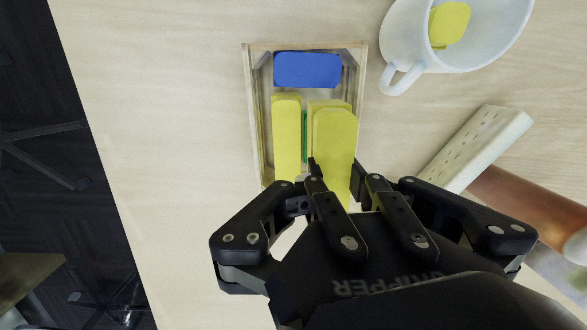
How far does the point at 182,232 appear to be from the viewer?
13.16 inches

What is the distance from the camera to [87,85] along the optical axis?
24.0 cm

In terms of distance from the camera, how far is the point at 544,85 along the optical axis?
25.7cm

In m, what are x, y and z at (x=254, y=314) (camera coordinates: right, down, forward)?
(-0.080, 0.309, 0.428)

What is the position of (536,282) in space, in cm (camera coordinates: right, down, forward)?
(48.4, 23.4, 41.3)

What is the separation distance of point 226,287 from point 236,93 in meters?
0.216

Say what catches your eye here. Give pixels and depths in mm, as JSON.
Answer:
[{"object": "yellow toy brick", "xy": [287, 129], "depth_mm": 205}, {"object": "white power strip", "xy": [464, 151], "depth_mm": 254}, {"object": "chair", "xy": [105, 304], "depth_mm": 1311}, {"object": "blue toy brick", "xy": [289, 67], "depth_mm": 181}]

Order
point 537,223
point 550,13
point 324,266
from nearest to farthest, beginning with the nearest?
point 324,266 < point 537,223 < point 550,13

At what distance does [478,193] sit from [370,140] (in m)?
0.151

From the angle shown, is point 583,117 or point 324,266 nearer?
point 324,266

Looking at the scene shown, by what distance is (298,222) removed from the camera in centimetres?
33.3

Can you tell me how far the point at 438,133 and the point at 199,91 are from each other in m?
0.313

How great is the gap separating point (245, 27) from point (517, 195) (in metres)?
0.343

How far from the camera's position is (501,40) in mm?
161

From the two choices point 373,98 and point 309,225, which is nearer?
point 309,225

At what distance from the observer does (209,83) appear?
0.244m

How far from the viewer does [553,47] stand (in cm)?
23.9

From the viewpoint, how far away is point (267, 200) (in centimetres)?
10.7
